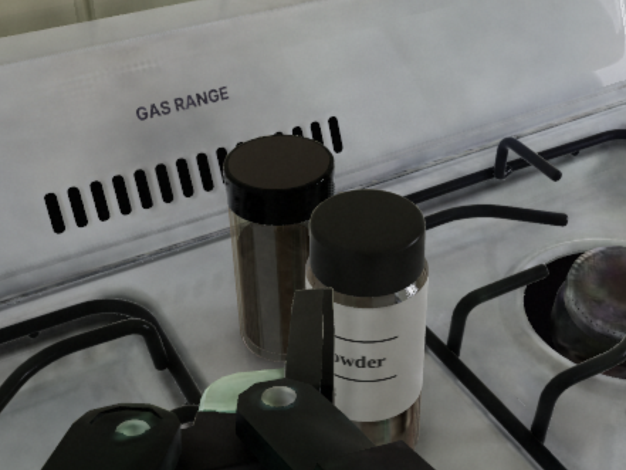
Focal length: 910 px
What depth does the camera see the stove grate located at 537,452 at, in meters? 0.355 meters
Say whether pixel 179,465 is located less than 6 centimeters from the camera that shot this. no
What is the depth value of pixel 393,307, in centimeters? 30.1 centimeters
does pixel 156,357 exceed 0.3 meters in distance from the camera yes
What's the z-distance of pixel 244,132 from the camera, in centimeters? 47.0 centimeters
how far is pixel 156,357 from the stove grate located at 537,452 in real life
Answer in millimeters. 165 millimeters
